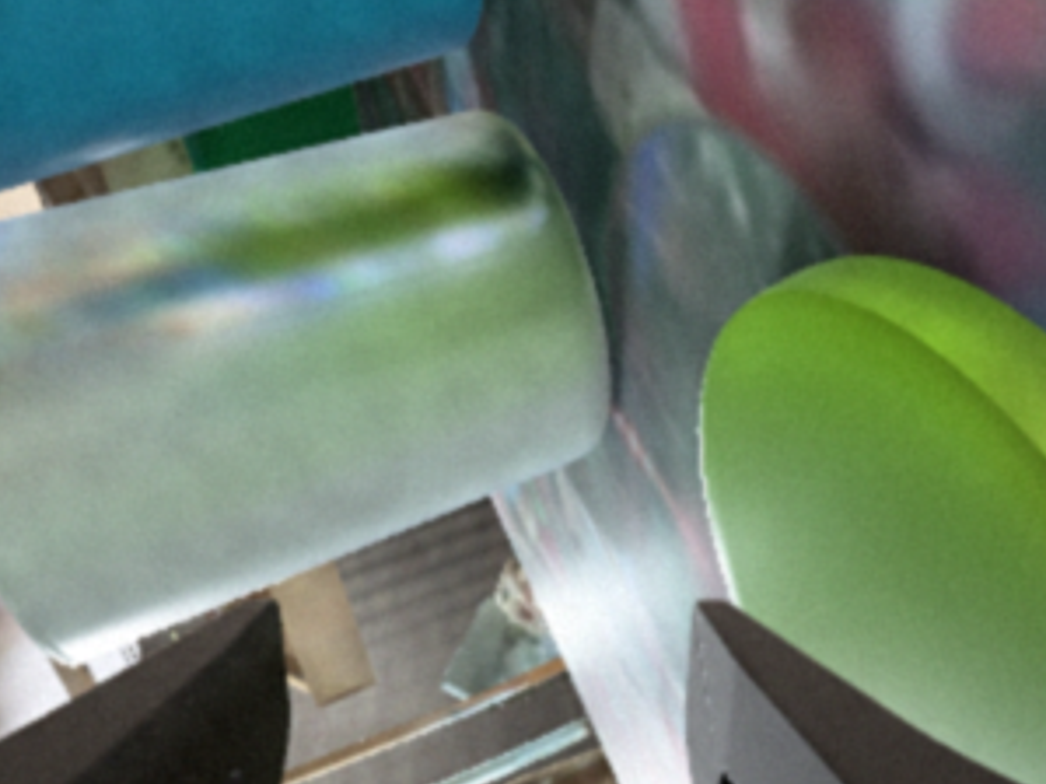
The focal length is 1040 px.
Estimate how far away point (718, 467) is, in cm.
21.8
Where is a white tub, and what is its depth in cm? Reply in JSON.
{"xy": [162, 456], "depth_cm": 26.3}
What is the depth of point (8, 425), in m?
0.253
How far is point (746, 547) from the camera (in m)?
0.217
